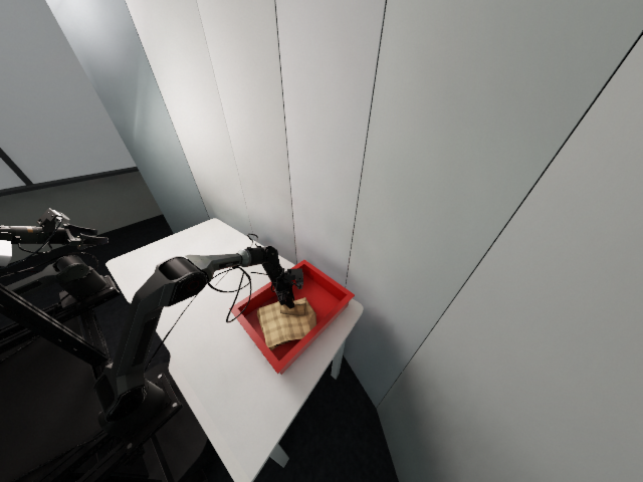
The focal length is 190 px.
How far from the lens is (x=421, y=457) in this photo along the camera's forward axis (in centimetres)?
69.0

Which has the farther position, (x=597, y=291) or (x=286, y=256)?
(x=286, y=256)

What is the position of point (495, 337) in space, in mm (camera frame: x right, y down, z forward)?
(357, 199, 388)

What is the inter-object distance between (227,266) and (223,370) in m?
0.364

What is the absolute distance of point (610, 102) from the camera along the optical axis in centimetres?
22.8

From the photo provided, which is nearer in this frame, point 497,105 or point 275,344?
point 497,105

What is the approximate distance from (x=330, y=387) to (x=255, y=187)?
52.01 inches

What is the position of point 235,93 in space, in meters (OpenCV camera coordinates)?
(-0.393, -0.673, 0.864)

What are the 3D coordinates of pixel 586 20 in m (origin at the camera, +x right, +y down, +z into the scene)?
(0.320, -0.267, 0.229)

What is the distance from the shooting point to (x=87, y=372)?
586 millimetres

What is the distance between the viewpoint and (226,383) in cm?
58.1

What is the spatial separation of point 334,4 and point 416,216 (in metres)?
0.592

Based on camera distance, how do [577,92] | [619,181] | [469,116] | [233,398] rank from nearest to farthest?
[619,181] < [577,92] < [469,116] < [233,398]

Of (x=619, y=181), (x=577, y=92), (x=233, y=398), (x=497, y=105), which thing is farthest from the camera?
(x=233, y=398)

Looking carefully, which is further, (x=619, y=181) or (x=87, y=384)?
(x=87, y=384)

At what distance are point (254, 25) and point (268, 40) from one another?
73 mm

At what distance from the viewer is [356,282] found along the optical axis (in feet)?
2.905

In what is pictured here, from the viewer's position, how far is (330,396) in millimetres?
1157

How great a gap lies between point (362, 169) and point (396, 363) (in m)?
0.787

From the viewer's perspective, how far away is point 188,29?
80.9 cm

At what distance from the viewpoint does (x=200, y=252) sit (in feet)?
3.497

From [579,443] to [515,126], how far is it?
0.490 meters

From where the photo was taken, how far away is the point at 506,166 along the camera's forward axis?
1.070 ft
